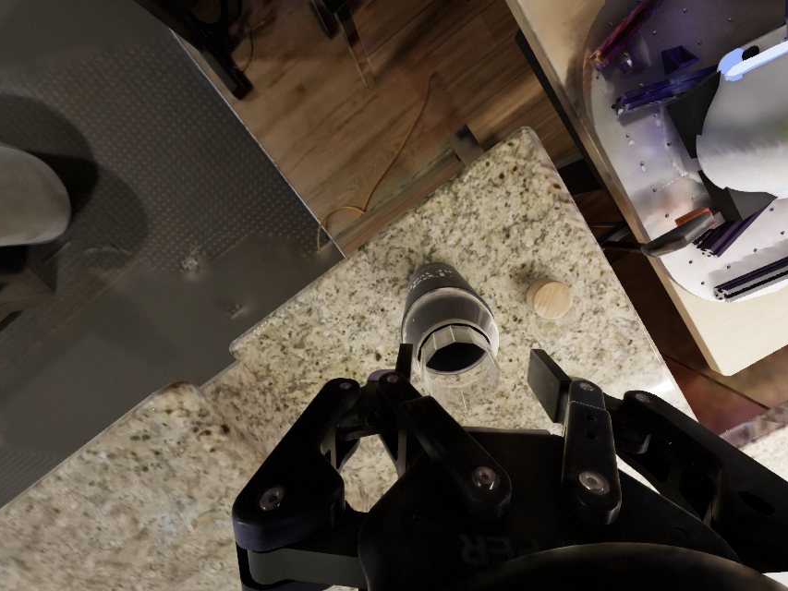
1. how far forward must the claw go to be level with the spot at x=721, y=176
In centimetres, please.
Something like 20.9 cm.
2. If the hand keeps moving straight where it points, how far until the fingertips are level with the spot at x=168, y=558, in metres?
Still 0.086 m.
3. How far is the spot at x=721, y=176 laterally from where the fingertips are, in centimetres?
Maybe 32.8 cm to the right.
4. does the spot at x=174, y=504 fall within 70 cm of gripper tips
yep
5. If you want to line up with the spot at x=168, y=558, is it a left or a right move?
It's left for the spot at x=168, y=558.
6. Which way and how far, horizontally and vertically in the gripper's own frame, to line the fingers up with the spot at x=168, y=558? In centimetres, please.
Move the gripper 31.7 cm to the left and 29.3 cm down.
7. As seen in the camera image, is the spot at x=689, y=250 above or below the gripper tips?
In the camera image, the spot at x=689, y=250 is above the gripper tips.
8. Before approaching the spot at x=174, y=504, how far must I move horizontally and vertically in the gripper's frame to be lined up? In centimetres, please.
The sideways and vertical offset from the gripper's axis to the spot at x=174, y=504 is 29.6 cm to the left and 21.7 cm down.
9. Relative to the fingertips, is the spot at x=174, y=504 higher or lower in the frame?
The spot at x=174, y=504 is lower in the frame.
